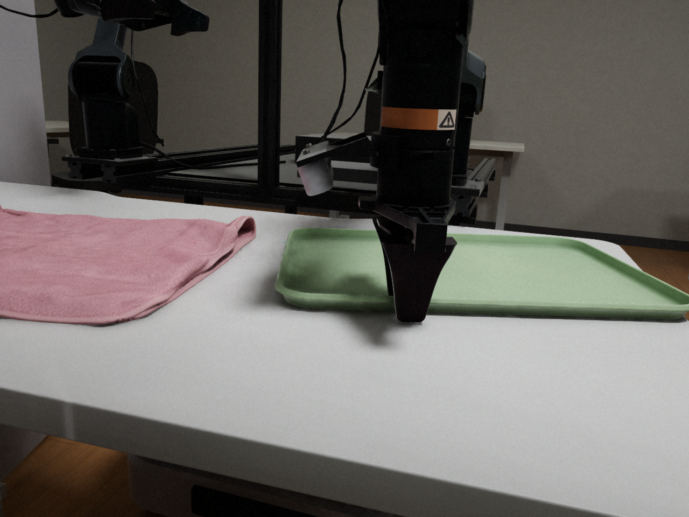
**Question:** Is the pink towel seen at (x=38, y=285) or the green tray seen at (x=518, y=266) the nearer one?
**Answer:** The pink towel

**Question:** Let me check the distance from the pink towel seen at (x=38, y=285) to the green tray seen at (x=518, y=266).
**Answer:** 0.471 meters

**Question:** Compute the depth of point (x=269, y=135) in camera coordinates.
**Answer:** 0.975 meters

